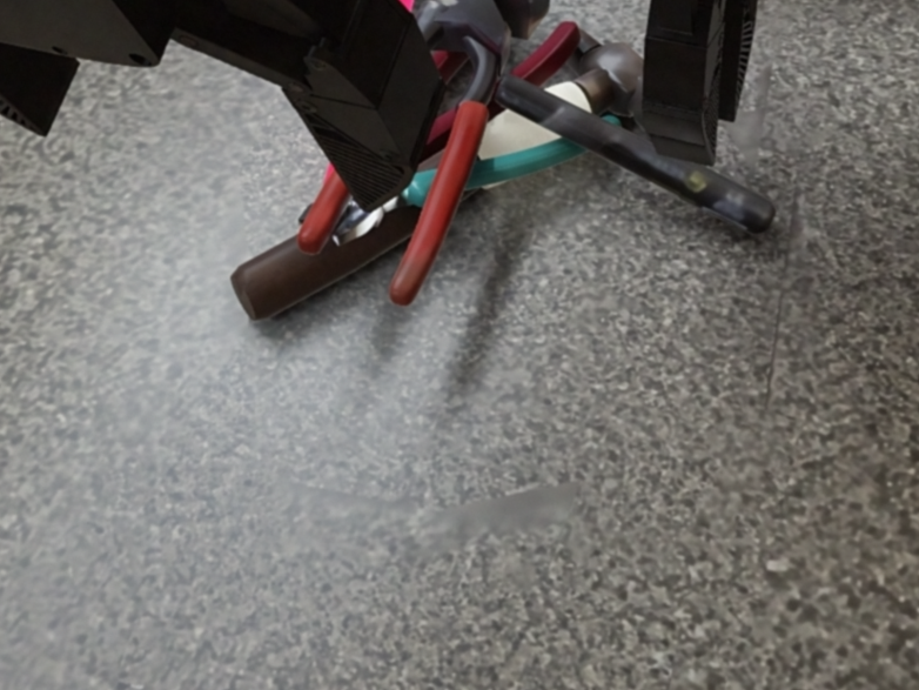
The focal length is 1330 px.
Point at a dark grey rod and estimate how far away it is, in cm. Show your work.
Pixel: (645, 165)
Opposite edges: (498, 85), (770, 222)
Size in pixels = √((770 - 498)² + (222 - 85)²) = 305 px
Actual size ≈ 14.1 cm
Depth = focal length · actual size / size in pixels = 1330 · 14.1 / 305 = 61.5 cm
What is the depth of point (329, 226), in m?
0.566
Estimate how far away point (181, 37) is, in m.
0.299
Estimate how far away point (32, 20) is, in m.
0.281
